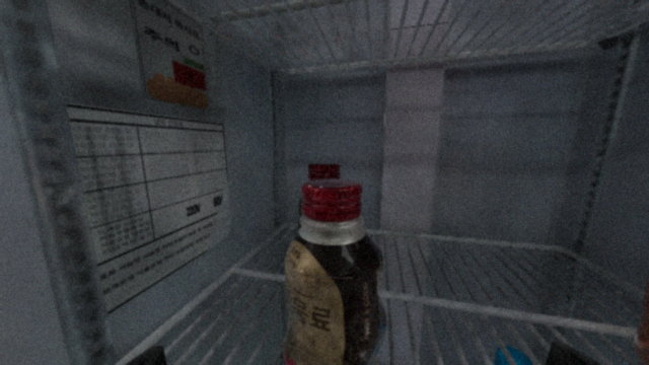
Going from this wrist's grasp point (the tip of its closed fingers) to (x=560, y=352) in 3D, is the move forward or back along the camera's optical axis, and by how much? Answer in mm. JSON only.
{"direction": "back", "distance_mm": 26}

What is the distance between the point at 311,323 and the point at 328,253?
4.3 centimetres

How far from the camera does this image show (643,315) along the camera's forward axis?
0.15 metres

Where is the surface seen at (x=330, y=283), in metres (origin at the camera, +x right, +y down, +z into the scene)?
(0.003, 0.052, 0.111)

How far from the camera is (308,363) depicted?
0.12 m

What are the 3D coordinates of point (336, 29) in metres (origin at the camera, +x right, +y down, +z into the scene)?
(0.012, -0.161, 0.227)

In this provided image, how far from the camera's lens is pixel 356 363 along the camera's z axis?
4.76 inches

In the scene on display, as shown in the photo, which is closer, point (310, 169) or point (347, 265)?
point (347, 265)

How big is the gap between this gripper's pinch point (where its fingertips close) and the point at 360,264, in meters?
0.04

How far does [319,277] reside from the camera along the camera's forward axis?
0.11 metres

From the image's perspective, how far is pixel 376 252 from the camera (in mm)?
129

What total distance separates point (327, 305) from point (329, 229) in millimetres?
40

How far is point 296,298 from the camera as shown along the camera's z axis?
12.3 centimetres

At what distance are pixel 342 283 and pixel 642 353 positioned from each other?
218mm

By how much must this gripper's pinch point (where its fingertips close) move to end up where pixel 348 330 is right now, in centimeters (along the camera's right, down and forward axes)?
(0.4, 3.0, 3.6)

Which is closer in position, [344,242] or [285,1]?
[344,242]

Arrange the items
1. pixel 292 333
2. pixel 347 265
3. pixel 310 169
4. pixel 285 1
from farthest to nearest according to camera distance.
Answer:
pixel 310 169
pixel 285 1
pixel 292 333
pixel 347 265

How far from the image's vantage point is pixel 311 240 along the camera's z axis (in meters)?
0.12

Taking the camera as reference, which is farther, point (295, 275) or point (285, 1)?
point (285, 1)

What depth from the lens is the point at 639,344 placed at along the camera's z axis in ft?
0.48

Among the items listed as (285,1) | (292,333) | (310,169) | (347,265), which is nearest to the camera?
(347,265)

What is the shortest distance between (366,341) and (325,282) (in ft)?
0.15

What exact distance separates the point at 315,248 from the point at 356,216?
0.03 m

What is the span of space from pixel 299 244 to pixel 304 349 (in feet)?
0.21

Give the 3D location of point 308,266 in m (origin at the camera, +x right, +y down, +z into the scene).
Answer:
(-0.008, 0.045, 0.114)

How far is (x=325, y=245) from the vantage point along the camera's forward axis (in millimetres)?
118

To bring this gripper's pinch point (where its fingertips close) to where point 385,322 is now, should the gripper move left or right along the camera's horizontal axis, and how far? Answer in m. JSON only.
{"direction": "right", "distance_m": 0.030}
